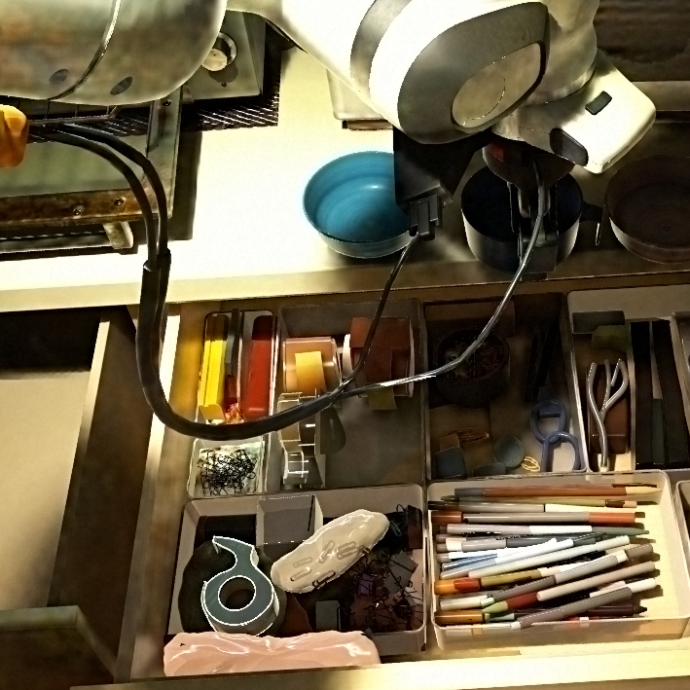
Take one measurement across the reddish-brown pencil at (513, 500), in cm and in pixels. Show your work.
Real size ≈ 18.2 cm
Edges: (441, 498), (636, 504)
Size in pixels = √((636 - 441)² + (504 - 498)²) = 195 px
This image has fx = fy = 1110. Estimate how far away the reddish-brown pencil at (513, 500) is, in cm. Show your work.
Depth = focal length · real size / size in pixels = 1110 · 18.2 / 195 = 103.6 cm
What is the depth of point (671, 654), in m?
0.817
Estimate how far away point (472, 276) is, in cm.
101.9
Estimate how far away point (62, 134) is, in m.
0.425
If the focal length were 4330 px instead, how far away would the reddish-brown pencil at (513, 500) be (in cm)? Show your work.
Depth = focal length · real size / size in pixels = 4330 · 18.2 / 195 = 404.1 cm
